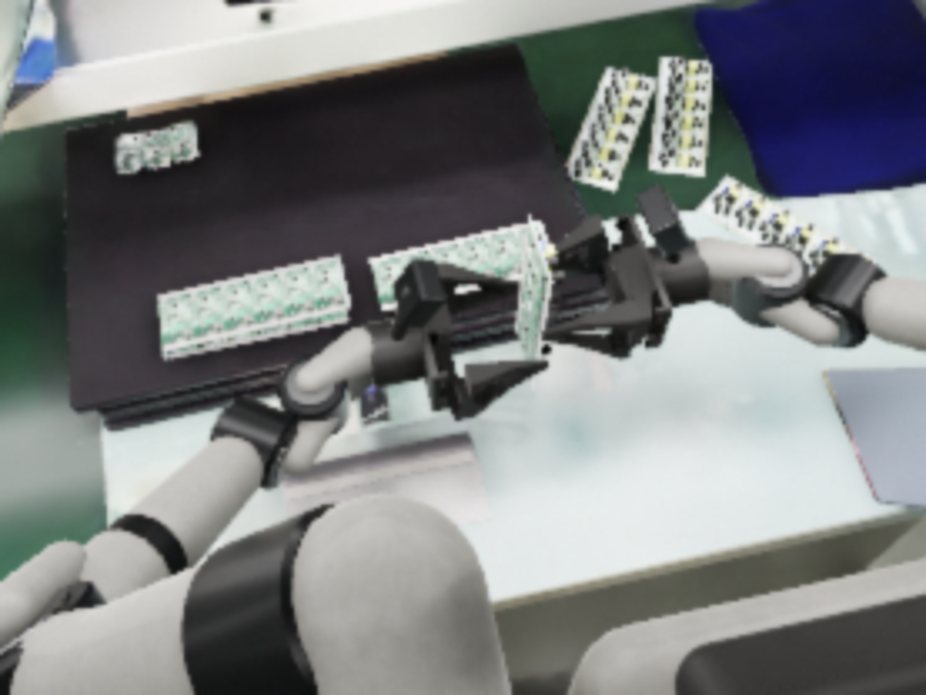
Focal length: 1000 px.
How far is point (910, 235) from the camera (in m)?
1.099
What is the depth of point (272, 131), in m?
1.152
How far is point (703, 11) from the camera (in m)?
1.301
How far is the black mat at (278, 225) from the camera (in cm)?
108.5
